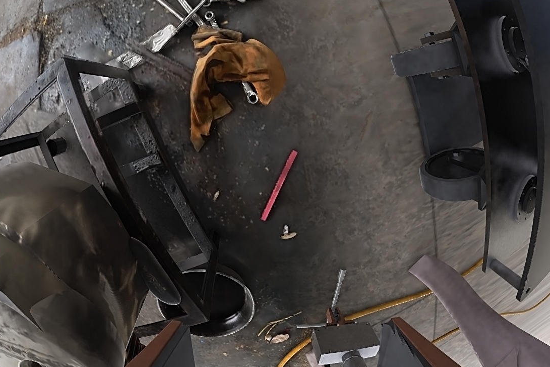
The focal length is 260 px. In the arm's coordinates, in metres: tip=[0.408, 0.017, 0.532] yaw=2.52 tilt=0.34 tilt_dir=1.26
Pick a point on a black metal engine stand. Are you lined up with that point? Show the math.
Black metal engine stand: pixel (83, 128)
Spot straight below the gripper: (252, 149)
Gap right in the picture ≈ -0.206 m
Gap up in the picture ≈ 0.076 m
Picture right, in the arm's axes = (cos(yaw), sin(yaw)) = (cos(2.52), sin(2.52)) = (-0.813, 0.582)
Picture up, in the arm's axes = (-sin(yaw), cos(yaw)) = (-0.582, -0.813)
Move = gap right × picture right + gap up × picture up = -0.206 × (-0.813, 0.582) + 0.076 × (-0.582, -0.813) = (0.123, -0.182) m
New position = tip + move = (0.408, 0.017) + (0.123, -0.182) = (0.531, -0.165) m
Length of the move = √(0.123² + (-0.182)²) = 0.220 m
Lined up (within 0.02 m)? 0.220 ≥ 0.02, so no
